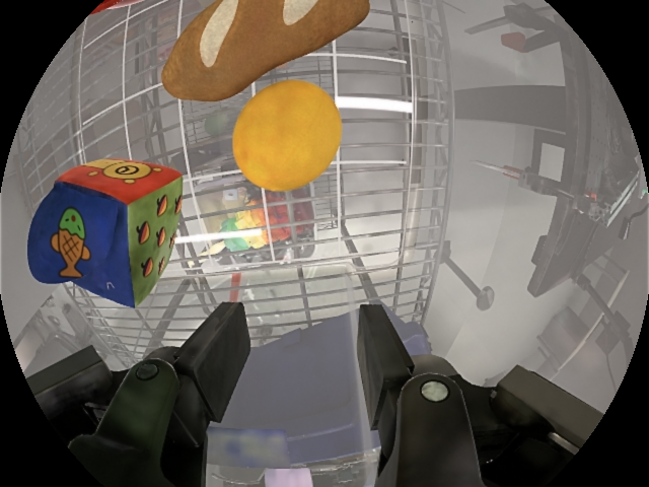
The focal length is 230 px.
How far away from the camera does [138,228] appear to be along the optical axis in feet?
0.32

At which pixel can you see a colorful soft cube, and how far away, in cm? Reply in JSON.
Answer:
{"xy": [105, 253], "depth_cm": 8.6}

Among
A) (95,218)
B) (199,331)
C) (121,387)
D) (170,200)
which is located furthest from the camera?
(170,200)

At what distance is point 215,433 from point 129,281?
4.06 inches

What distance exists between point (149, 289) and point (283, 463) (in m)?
0.14

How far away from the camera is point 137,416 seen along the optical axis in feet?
0.06

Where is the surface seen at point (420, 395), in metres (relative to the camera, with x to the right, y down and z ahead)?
(0.016, 0.026, 0.030)

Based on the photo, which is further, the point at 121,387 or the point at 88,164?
the point at 88,164

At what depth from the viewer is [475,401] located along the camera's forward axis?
0.097 ft

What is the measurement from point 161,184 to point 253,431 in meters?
0.16

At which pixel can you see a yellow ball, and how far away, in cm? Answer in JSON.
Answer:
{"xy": [291, 120], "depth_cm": 9.1}

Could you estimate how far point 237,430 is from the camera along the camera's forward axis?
9.0 cm

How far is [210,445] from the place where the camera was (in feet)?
0.26

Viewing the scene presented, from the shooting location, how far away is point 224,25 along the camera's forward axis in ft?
0.22

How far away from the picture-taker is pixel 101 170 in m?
0.09

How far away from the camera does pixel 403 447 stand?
21 mm

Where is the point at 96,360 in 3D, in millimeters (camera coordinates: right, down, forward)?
(-51, 26, 27)

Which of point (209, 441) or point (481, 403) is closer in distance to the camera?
point (481, 403)

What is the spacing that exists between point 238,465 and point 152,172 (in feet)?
0.62
